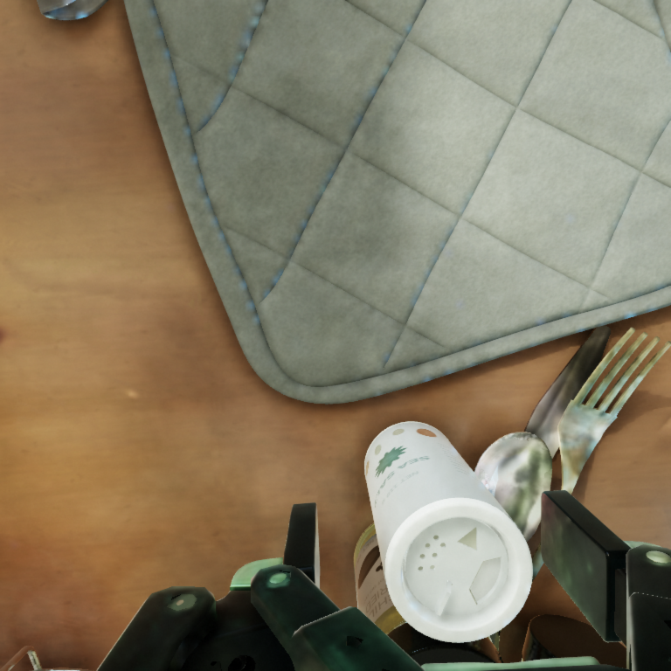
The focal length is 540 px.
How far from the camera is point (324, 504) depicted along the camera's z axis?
0.240 metres

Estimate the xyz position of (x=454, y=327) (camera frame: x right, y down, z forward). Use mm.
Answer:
(51, -4, 227)

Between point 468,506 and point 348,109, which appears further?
point 348,109

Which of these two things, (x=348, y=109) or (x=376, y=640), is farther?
(x=348, y=109)

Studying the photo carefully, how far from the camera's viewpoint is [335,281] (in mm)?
226

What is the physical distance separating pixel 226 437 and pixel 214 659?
137 mm

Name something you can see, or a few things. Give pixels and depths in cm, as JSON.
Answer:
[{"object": "white cylindrical container", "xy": [448, 547], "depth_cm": 14.9}, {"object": "fork", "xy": [575, 439], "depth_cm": 23.4}]

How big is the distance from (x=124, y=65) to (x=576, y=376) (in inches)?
9.16

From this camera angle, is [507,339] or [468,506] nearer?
[468,506]

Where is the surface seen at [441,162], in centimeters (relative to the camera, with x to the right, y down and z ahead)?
(4.4, -7.2, 22.1)

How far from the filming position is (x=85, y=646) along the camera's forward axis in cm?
24.4

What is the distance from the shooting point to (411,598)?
0.149 m

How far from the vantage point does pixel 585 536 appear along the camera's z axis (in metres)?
0.131

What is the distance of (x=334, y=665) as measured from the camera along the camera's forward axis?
0.081 meters

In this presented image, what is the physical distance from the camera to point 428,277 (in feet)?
0.745

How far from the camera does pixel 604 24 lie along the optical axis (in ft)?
0.714

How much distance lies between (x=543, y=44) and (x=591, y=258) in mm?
89

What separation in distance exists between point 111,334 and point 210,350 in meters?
0.043
